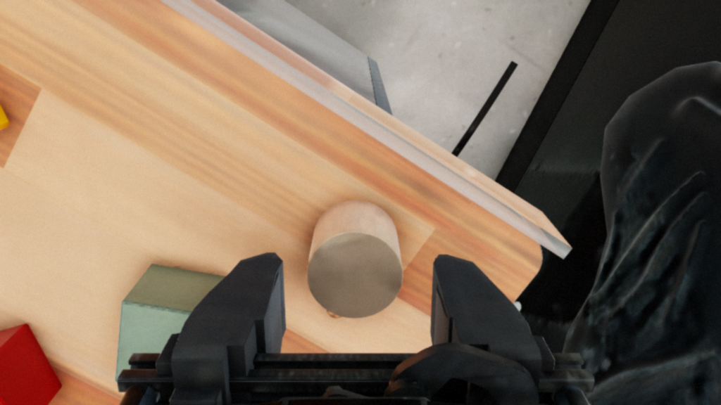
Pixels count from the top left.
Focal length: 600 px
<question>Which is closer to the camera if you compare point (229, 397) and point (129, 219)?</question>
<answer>Point (229, 397) is the nearer one.</answer>
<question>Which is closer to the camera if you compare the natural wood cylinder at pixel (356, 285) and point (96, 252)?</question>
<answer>The natural wood cylinder at pixel (356, 285) is the nearer one.</answer>
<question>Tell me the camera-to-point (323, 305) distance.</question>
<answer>Depth: 18.4cm.</answer>
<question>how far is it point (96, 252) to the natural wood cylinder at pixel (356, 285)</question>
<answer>Roughly 9.5cm.</answer>
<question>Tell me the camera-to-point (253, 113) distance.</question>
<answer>Maybe 19.4cm.</answer>
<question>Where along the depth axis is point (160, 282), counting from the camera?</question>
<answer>Somewhere near 19.9cm.</answer>
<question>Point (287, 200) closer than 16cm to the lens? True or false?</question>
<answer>False</answer>
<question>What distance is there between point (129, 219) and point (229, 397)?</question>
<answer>10.0cm</answer>
